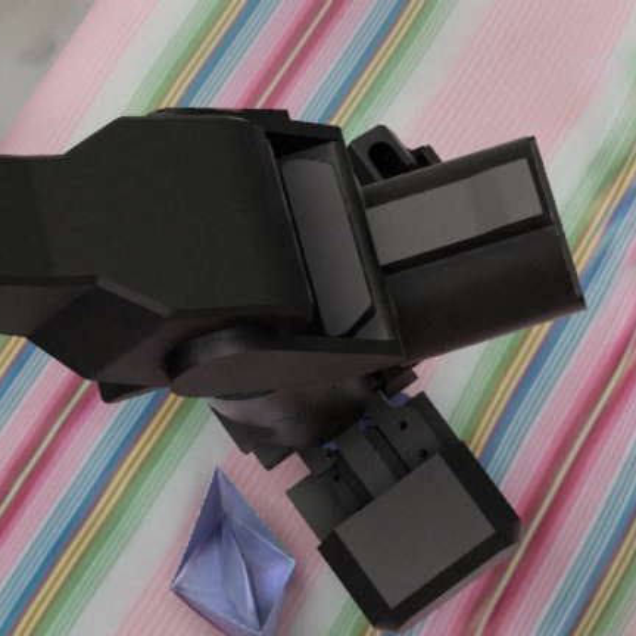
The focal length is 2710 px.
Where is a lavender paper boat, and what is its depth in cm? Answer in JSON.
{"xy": [249, 561], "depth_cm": 102.2}
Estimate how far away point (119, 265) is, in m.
0.726
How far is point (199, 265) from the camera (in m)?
0.740
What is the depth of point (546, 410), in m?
1.066
